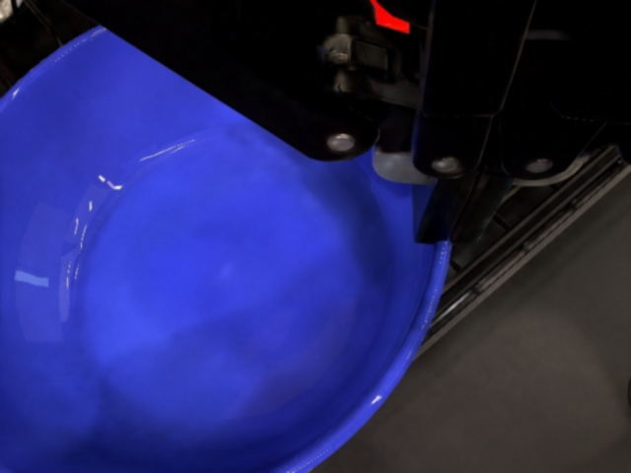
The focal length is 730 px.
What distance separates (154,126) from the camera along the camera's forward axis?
23.5 cm

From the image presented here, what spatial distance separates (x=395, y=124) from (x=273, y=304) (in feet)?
0.324

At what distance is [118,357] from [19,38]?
30.7 cm

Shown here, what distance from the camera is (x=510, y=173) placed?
0.125 meters

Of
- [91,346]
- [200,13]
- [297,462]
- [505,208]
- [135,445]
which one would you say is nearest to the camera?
[200,13]

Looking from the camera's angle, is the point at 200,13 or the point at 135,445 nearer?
the point at 200,13

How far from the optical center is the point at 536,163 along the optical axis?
0.397ft

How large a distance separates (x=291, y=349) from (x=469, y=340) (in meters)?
0.158

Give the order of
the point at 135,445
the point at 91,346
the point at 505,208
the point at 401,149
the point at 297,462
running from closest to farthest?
1. the point at 401,149
2. the point at 297,462
3. the point at 135,445
4. the point at 91,346
5. the point at 505,208

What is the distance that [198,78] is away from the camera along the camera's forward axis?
10.2 centimetres

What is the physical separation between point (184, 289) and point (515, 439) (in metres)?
0.178

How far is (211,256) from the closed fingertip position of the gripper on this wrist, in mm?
80

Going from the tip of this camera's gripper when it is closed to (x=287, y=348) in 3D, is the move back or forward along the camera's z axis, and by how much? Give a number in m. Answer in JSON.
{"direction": "forward", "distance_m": 0.035}

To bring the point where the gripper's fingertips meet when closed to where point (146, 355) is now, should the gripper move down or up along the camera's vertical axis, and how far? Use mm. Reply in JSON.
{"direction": "down", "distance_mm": 42}

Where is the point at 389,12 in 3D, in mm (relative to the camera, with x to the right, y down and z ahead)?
(10, -29, 94)

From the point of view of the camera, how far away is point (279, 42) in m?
0.118

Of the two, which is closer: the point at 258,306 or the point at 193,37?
the point at 193,37

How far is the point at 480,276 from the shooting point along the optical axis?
0.868 ft

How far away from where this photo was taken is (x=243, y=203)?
0.225 meters

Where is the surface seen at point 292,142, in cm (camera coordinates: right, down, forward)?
(-0.4, -1.5, 11.7)

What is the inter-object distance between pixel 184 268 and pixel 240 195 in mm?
28

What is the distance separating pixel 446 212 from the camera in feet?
0.486

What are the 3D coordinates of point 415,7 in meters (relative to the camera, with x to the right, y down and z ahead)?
(0.013, -0.029, 0.091)

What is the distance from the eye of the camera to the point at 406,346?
0.505 feet

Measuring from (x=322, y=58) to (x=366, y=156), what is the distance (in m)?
0.094

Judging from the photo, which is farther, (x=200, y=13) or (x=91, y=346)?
(x=91, y=346)

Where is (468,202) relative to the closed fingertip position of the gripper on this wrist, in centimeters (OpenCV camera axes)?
(0.1, 0.0, -2.5)
